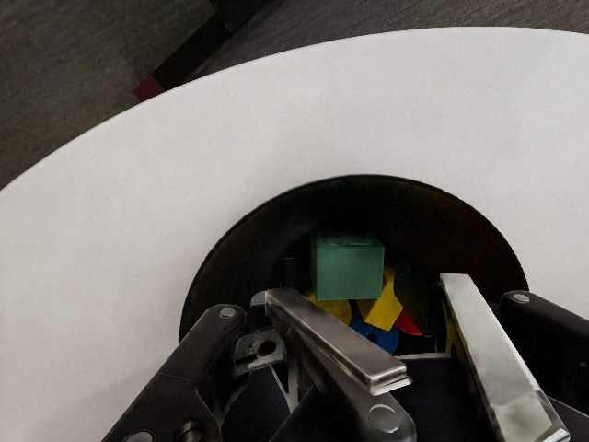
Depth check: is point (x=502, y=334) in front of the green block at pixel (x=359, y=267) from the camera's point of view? Yes
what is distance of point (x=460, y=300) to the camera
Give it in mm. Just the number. 99
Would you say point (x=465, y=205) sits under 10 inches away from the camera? Yes
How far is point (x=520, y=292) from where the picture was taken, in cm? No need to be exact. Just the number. 12
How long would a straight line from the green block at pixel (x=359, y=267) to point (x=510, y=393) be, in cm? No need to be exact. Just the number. 12
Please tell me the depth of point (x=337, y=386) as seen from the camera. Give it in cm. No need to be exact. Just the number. 7
